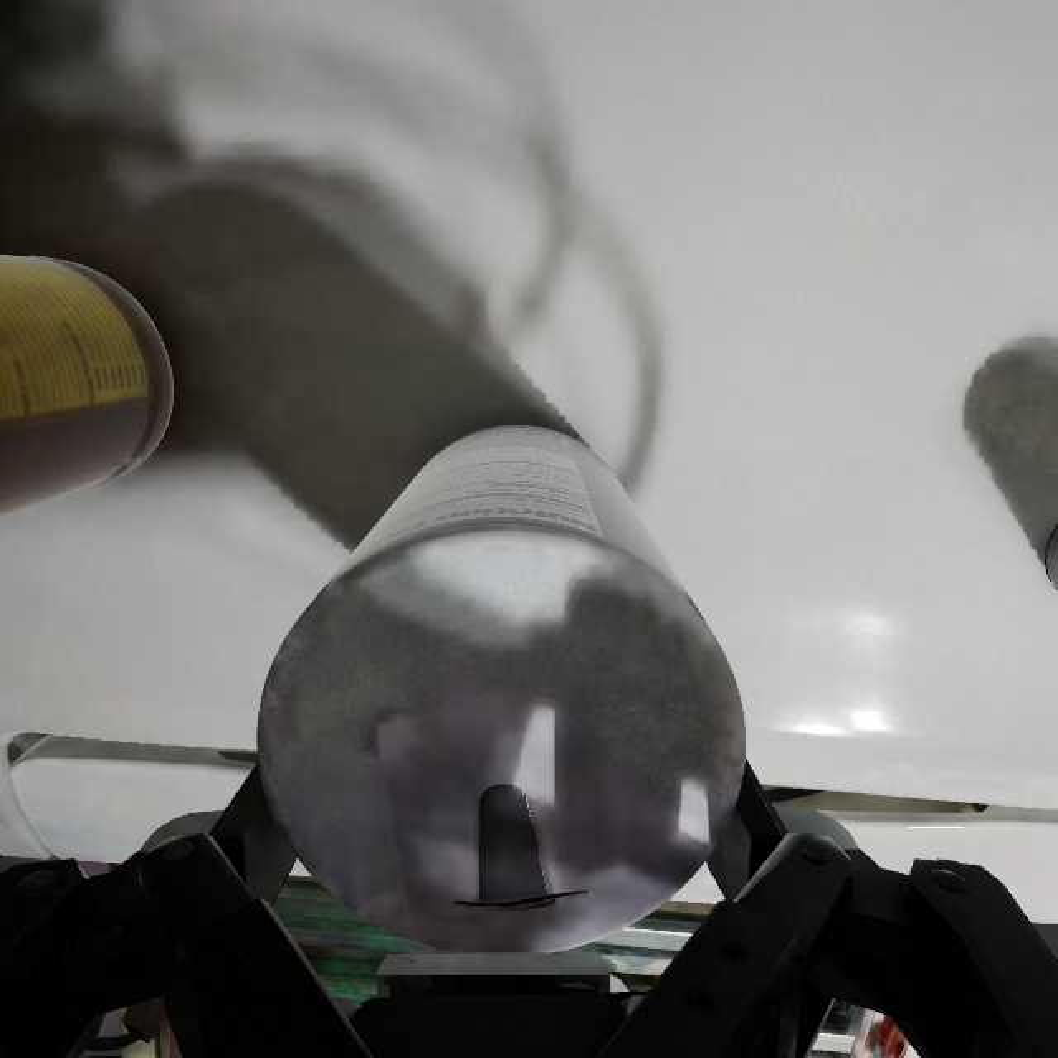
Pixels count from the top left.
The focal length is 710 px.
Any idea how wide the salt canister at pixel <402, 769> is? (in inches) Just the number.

3.3

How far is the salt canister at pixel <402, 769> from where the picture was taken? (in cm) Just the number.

12.4

